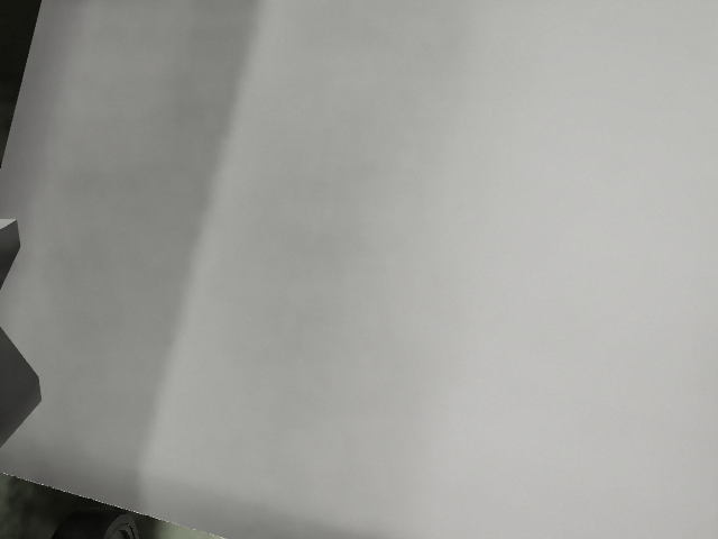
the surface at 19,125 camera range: 392 mm
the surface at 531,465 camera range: 372 mm
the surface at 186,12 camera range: 378 mm
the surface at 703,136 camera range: 363 mm
